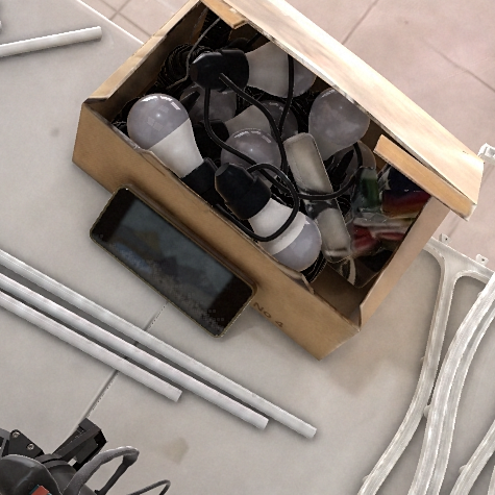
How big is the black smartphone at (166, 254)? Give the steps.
Physical size ≈ 17.1 cm
Edges: (105, 206), (240, 314)
Size in pixels = sqrt((240 - 105)^2 + (314 - 206)^2) = 173 px
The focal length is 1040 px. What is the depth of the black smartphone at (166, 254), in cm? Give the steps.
Distance from the camera = focal length * physical size / size in pixels = 1040 * 17.1 / 173 = 102.8 cm
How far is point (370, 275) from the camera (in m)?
1.071
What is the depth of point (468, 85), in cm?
212.5
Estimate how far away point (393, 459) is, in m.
1.044
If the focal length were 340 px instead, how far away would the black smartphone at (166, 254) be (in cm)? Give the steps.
Distance from the camera = focal length * physical size / size in pixels = 340 * 17.1 / 173 = 33.6 cm
